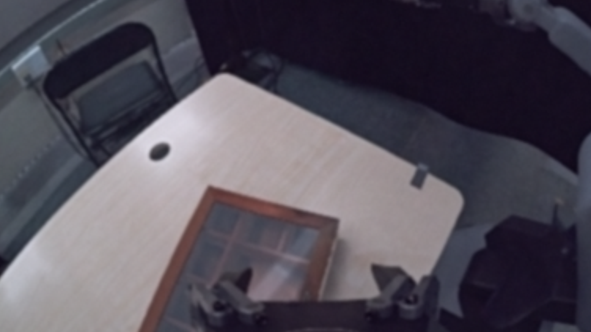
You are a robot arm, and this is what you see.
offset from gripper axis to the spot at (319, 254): right: 12 millimetres, then down: 23 millimetres
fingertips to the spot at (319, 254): 131 millimetres
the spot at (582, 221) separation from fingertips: 419 millimetres
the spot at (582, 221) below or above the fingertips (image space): above
